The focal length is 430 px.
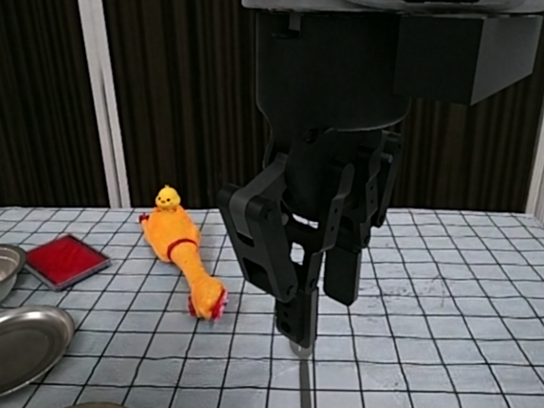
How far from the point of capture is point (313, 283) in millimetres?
216

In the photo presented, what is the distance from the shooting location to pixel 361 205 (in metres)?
0.233

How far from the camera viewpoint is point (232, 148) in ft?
3.393

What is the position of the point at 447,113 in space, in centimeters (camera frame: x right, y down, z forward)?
(40.3, -20.9, 94.0)

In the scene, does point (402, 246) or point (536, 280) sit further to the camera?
point (402, 246)

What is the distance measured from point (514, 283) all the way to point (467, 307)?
0.100 metres

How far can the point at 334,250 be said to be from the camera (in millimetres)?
265

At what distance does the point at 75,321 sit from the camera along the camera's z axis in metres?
0.572

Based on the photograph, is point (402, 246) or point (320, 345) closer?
point (320, 345)

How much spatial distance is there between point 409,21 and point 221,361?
0.457m

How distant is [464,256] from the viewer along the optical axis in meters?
0.679

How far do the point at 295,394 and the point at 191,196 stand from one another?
70.5 centimetres

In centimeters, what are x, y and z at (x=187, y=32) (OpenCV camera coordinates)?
(-18.3, -37.9, 89.9)

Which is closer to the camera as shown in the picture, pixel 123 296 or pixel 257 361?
pixel 257 361

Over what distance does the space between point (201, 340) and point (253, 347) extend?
2.50 inches

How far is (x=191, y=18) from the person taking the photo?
887 mm

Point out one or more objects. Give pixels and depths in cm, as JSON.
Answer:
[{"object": "silver metal plate", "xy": [14, 359], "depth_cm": 51.9}, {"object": "rubber chicken", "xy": [166, 242], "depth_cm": 64.6}, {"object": "red flat box", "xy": [76, 265], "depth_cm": 65.6}]

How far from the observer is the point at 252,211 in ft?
0.560
